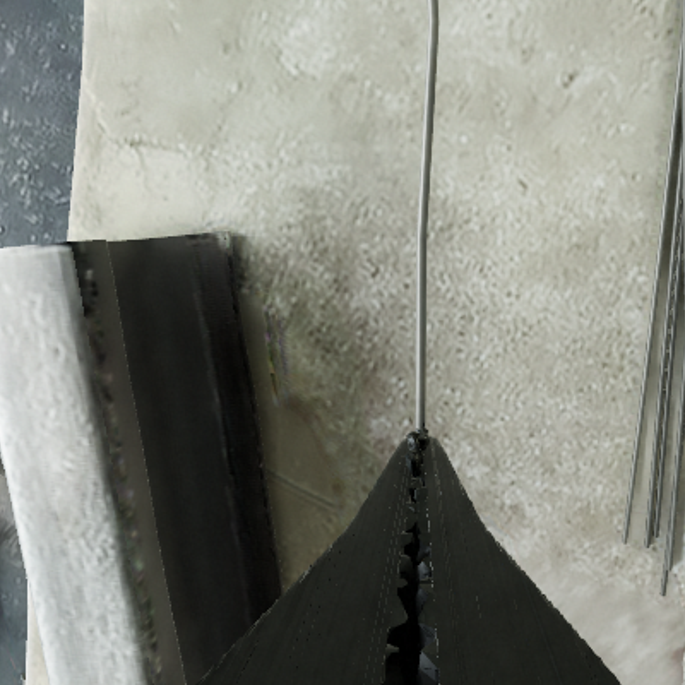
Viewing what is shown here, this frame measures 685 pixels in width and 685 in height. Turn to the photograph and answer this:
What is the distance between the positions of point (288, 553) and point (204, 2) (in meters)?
0.226

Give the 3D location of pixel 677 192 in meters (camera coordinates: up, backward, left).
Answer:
(0.056, -0.138, -0.125)

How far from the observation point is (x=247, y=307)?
0.634ft

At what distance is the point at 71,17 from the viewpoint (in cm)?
28.1

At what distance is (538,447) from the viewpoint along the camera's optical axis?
0.601 feet

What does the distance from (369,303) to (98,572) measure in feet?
0.380

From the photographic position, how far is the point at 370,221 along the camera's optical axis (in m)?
0.171

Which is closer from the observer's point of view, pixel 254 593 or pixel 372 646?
pixel 372 646

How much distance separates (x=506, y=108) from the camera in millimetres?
145

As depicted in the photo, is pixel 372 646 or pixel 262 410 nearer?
pixel 372 646

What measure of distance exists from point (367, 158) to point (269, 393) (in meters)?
0.104

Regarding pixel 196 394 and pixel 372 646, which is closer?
pixel 372 646

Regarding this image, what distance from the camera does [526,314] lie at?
16.8cm

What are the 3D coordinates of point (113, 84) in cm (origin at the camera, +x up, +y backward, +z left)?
(10.4, -17.9, 8.5)

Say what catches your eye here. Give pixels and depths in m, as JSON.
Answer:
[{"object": "single grey metal spoke", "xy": [434, 21], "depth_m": 0.071}]

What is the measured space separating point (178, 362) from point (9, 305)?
59 millimetres

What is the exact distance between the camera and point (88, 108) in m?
0.186

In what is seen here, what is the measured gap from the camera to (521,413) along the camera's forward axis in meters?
0.181
